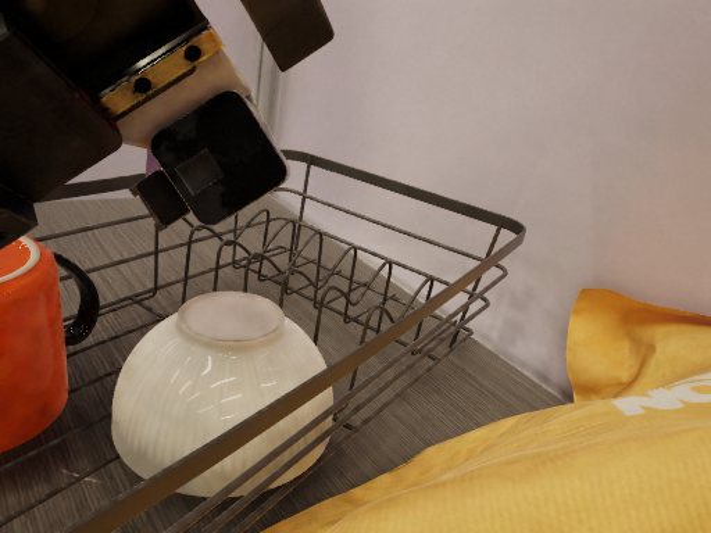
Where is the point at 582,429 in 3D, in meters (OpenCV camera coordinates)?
(0.082, 0.059, 0.206)

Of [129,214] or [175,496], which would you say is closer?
[175,496]

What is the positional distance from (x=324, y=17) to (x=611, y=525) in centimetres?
16.7

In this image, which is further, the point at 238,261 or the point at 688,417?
the point at 238,261

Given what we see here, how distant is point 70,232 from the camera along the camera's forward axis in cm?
38.4

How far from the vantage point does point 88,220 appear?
61.3cm

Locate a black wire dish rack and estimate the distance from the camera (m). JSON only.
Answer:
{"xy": [146, 490], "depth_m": 0.159}

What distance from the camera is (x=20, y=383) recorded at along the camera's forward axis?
0.880 ft

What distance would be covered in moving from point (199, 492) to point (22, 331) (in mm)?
110

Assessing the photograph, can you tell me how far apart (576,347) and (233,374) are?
0.280m

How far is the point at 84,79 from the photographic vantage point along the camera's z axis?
0.193 metres

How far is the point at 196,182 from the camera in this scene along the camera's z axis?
234 mm

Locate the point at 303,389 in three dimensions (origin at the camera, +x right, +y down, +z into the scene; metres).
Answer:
(-0.019, 0.046, 0.212)

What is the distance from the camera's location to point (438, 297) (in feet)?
0.990

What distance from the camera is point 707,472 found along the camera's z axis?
0.507 feet

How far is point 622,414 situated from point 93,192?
0.355 metres

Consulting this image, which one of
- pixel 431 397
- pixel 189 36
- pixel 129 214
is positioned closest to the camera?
pixel 189 36

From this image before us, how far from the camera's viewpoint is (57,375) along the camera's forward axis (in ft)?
0.964
